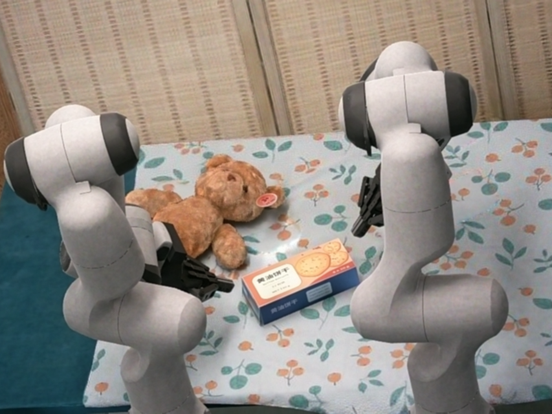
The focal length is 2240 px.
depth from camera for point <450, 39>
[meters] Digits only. 4.59
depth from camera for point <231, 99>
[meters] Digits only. 4.90
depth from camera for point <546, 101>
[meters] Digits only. 4.67
